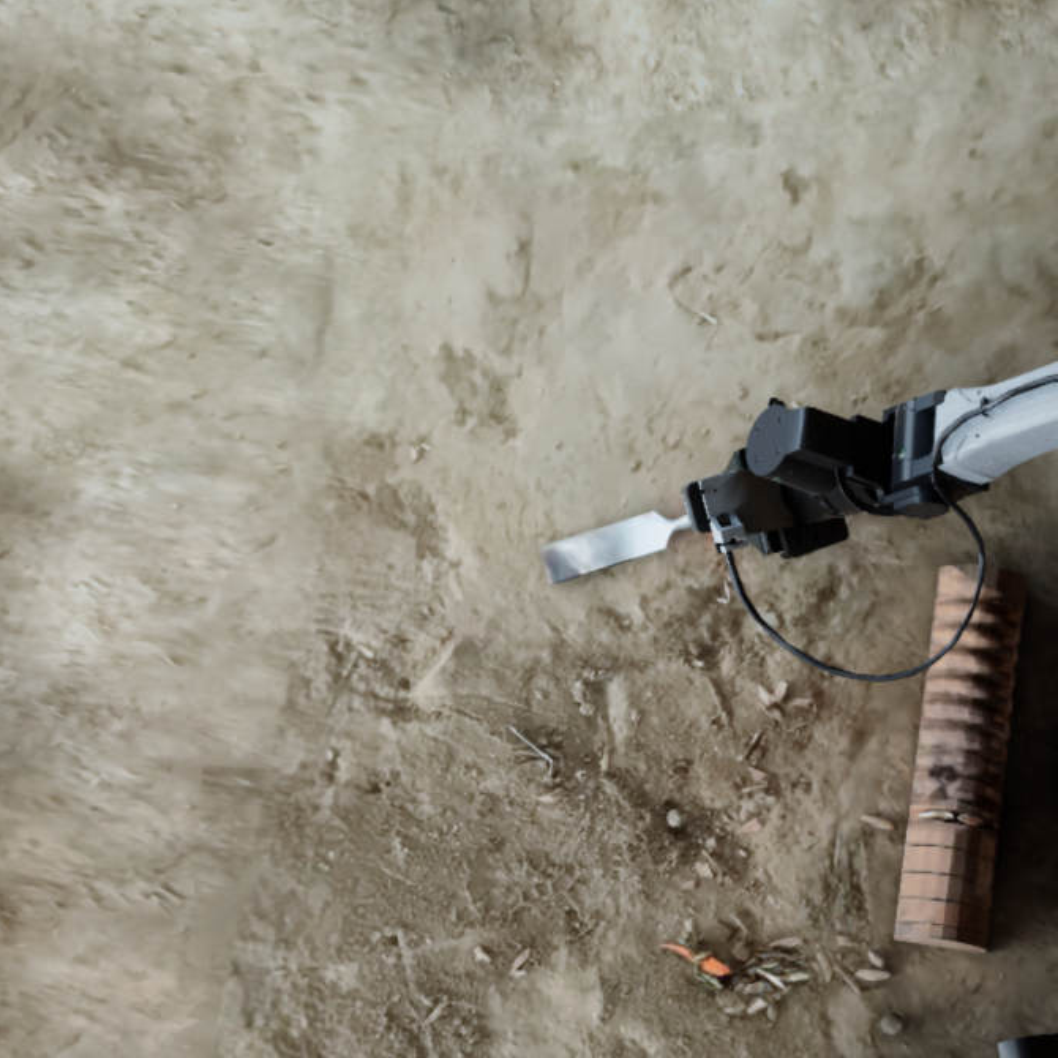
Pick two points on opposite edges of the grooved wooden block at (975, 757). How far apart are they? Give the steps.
Actual size ≈ 7.2 cm
Opposite edges: (917, 751), (1007, 761)
Size in the image = √((1007 − 917)² + (761 − 751)²) = 91 px
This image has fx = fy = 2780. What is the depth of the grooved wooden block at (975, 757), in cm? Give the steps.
Depth = focal length × actual size / size in the image = 2780 × 7.2 / 91 = 220.0 cm
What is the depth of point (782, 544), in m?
2.229
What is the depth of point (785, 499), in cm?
221.8
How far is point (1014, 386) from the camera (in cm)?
201.1
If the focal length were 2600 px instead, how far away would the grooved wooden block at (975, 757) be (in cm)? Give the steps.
Depth = focal length × actual size / size in the image = 2600 × 7.2 / 91 = 205.7 cm
